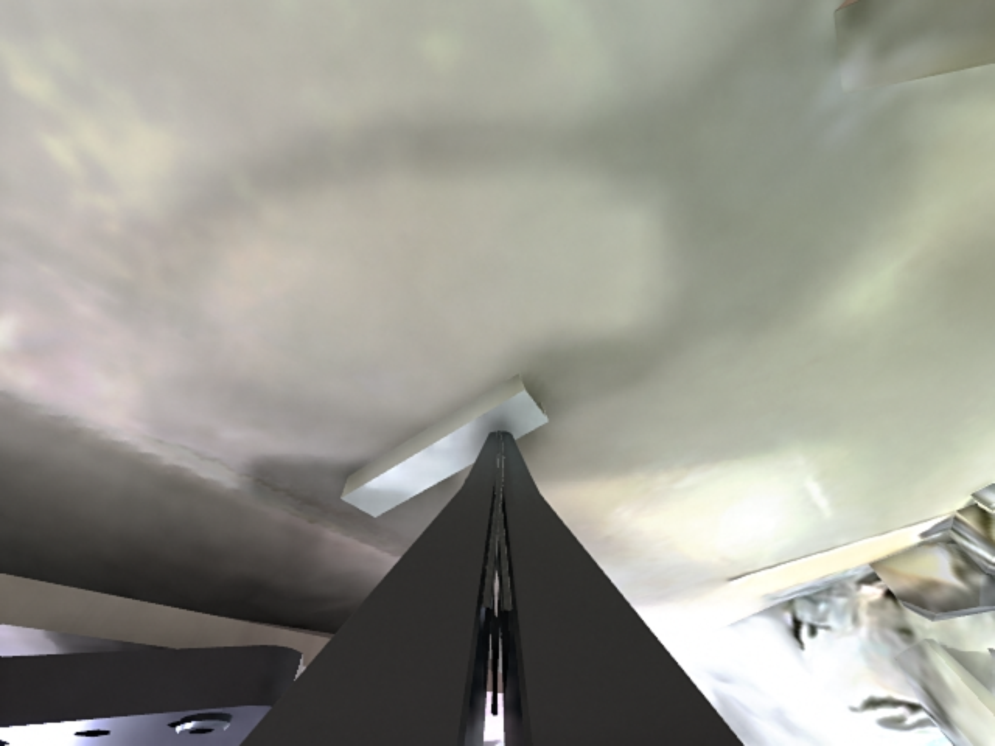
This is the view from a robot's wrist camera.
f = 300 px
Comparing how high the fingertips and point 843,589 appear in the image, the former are higher.
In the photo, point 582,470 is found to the right of the gripper.
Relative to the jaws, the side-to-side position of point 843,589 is 30 cm right.
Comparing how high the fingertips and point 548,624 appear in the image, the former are higher.
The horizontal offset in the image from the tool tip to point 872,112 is 9 cm right.
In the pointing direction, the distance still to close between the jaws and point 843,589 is 5 cm.
